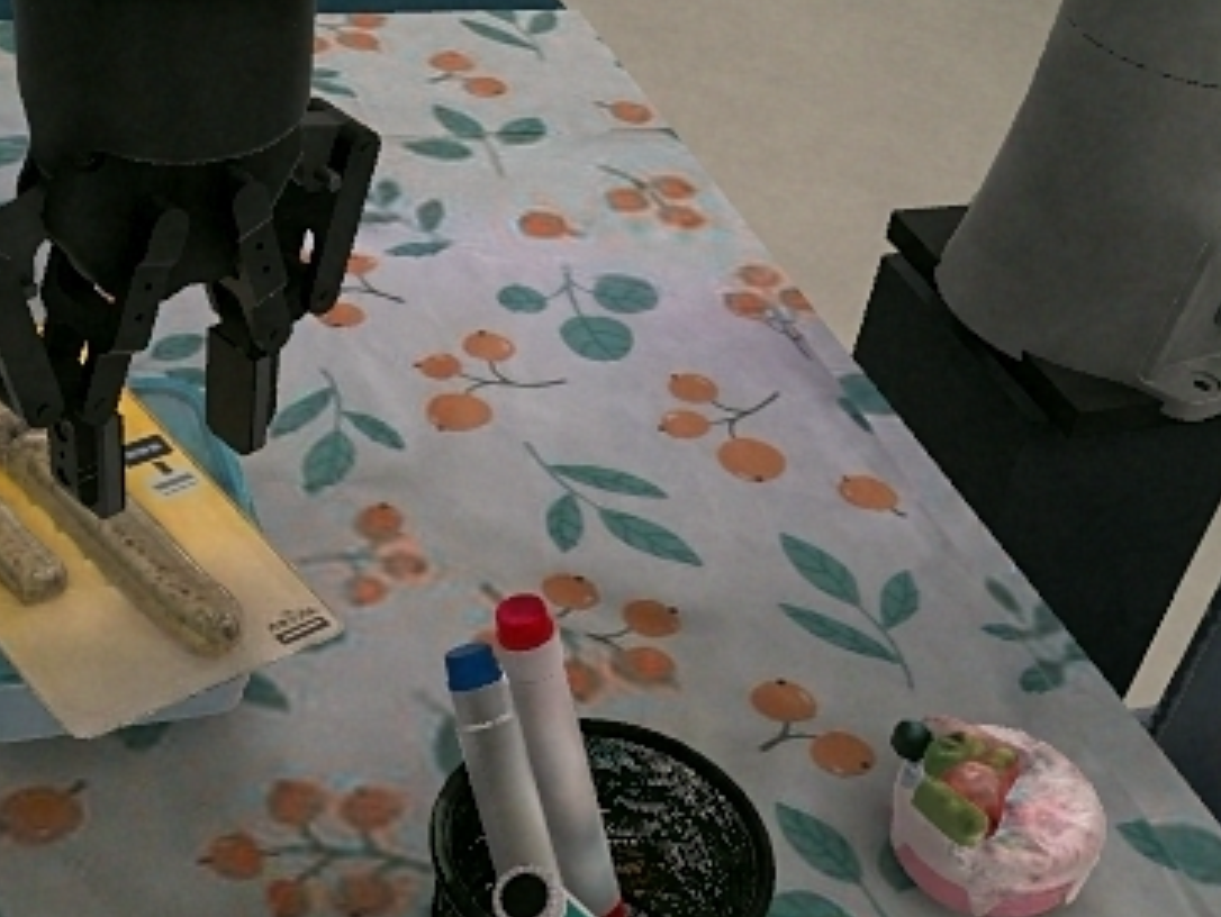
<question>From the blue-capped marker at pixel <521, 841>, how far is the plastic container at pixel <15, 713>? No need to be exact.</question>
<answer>Around 19cm.</answer>
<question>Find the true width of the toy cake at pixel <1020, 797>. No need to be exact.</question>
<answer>Around 7cm.</answer>
